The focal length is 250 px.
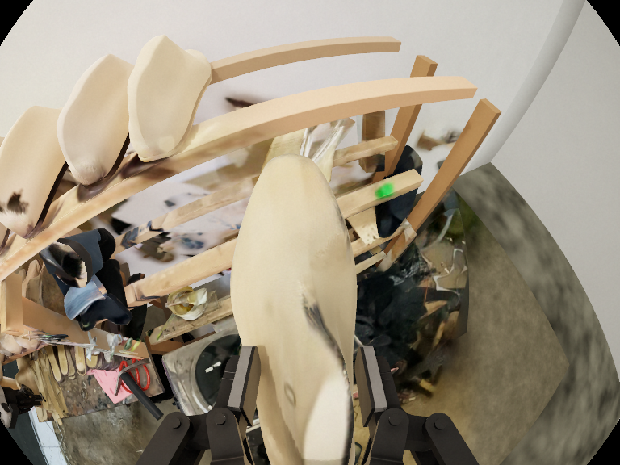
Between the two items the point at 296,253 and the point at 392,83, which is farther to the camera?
the point at 392,83

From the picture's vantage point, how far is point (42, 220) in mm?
149

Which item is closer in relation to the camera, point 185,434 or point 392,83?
point 185,434

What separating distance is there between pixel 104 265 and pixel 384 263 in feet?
3.041

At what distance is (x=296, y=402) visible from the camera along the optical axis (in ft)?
0.270

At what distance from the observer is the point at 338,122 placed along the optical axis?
0.541 metres

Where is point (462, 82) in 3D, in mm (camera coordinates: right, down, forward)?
(244, -239, 295)

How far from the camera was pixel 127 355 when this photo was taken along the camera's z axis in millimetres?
434

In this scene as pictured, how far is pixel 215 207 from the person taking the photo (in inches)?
19.29

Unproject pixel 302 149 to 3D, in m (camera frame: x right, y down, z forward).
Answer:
(-0.016, -0.172, 0.498)

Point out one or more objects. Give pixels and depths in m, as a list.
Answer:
- folded dark garment (66, 264): 0.246 m

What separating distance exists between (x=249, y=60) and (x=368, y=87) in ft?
0.600

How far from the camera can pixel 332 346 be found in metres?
0.090

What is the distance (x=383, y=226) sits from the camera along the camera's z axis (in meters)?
0.698

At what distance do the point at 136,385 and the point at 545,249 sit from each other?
2.216 meters

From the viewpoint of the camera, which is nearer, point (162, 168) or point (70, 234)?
point (162, 168)

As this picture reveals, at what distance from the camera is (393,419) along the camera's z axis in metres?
0.072

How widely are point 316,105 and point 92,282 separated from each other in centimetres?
44.2
